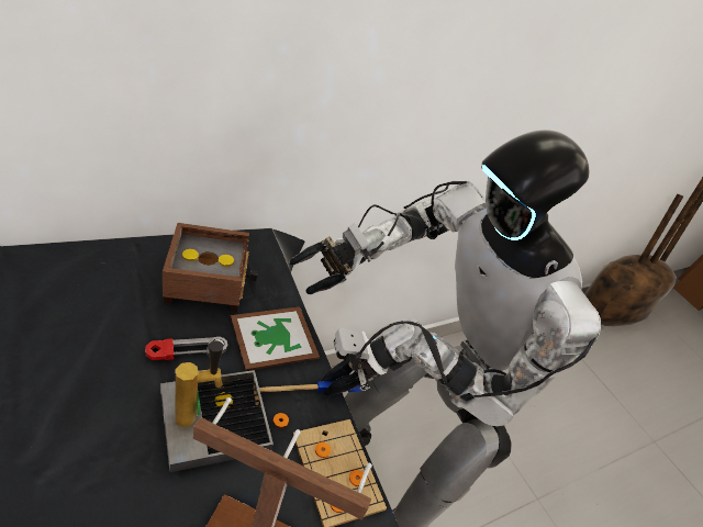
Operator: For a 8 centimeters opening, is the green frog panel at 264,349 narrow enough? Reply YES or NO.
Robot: NO
